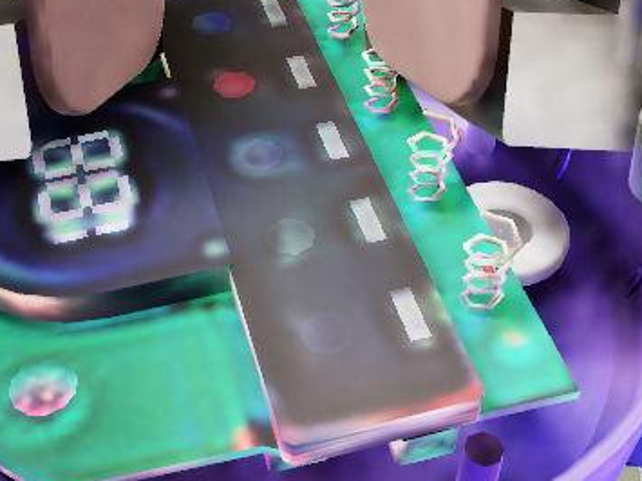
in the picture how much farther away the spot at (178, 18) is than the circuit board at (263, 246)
About 1.2 inches.
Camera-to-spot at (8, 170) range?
About 5.0 inches.
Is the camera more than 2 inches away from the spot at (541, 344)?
Yes.
